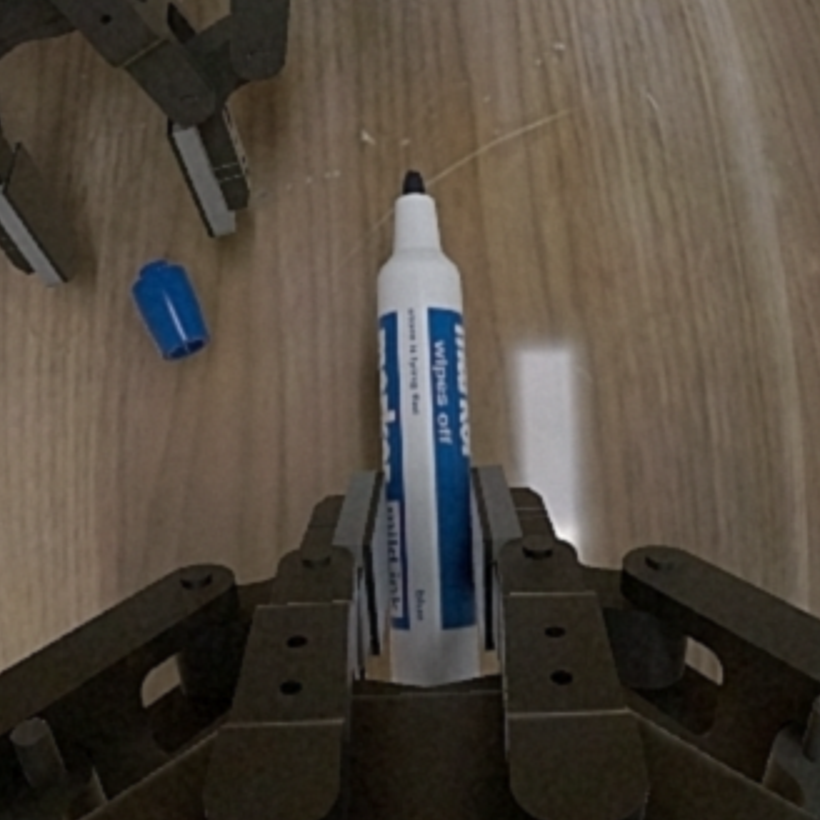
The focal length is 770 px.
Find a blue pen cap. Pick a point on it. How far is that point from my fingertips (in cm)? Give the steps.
Where the fingertips would meet: pixel (429, 525), depth: about 15.6 cm
Blue pen cap: pixel (168, 326), depth: about 21.0 cm
Ahead = object depth - fingertip depth = 21.0 - 15.6 = 5.4 cm
Right of the fingertips: about -7.2 cm
Down from the fingertips: about -5.0 cm
Total distance = sqrt(ahead^2 + right^2 + down^2) = sqrt(5.4^2 + (-7.2)^2 + (-5.0)^2) = 10.3 cm
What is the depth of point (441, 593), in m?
0.148
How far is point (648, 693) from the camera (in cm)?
11.0
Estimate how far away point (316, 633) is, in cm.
8.9
